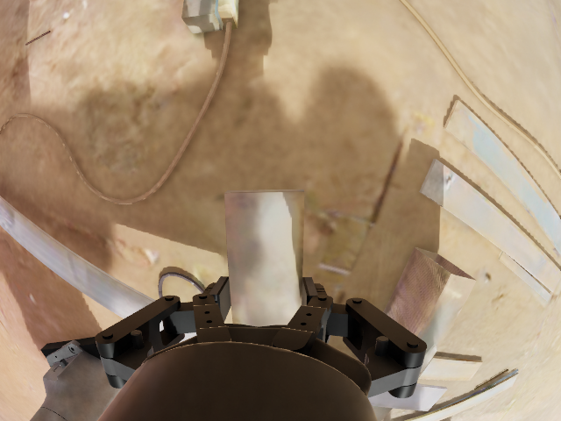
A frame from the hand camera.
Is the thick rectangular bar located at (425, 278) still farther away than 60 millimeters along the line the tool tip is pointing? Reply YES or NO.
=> YES.
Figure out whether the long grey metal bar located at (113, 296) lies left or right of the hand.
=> It's left for the long grey metal bar located at (113, 296).
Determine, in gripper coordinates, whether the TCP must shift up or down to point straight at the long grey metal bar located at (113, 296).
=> In gripper coordinates, the vertical direction toward the long grey metal bar located at (113, 296) is down.
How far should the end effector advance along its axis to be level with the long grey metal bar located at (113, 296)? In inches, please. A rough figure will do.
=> It's 3 inches.
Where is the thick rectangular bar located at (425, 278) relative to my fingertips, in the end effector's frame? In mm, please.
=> Using the gripper's own axes, the move from the fingertips to the thick rectangular bar located at (425, 278) is 181 millimeters right, 31 millimeters down and 95 millimeters forward.
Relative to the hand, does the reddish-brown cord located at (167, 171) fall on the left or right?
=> Confirmed: left.
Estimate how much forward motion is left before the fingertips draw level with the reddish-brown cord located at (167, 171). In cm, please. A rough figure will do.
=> Close to 13 centimeters.
